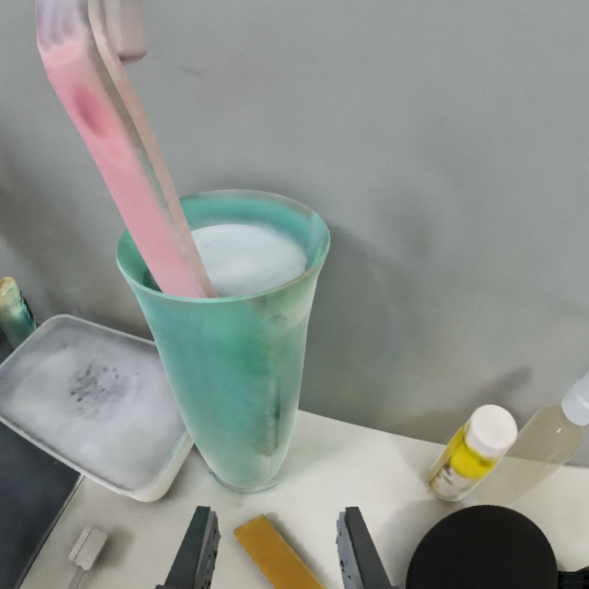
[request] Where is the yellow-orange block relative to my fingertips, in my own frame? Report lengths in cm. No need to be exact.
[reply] left 0, down 9, forward 6
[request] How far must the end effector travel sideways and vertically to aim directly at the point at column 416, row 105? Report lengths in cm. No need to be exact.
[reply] right 6, up 15
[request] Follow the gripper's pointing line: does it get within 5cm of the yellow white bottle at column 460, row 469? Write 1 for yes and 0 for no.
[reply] 0
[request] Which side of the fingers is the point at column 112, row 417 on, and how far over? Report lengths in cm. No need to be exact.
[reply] left 12
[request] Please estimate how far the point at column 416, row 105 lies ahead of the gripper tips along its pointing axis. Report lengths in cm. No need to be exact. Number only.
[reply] 4
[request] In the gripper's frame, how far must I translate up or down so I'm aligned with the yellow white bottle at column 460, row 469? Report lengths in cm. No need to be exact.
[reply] down 4
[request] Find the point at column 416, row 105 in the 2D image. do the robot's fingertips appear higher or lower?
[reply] lower
